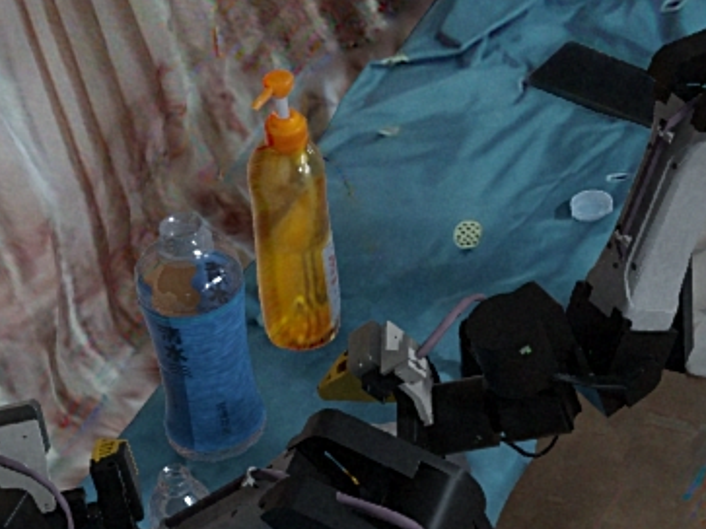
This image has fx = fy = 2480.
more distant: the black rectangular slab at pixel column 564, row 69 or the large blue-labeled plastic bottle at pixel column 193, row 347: the black rectangular slab
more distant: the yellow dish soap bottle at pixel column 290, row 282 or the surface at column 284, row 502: the yellow dish soap bottle at pixel column 290, row 282
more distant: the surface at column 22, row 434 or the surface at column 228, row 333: the surface at column 228, row 333
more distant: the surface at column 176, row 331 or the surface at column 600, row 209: the surface at column 600, row 209
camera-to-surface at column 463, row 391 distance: 1.91 m
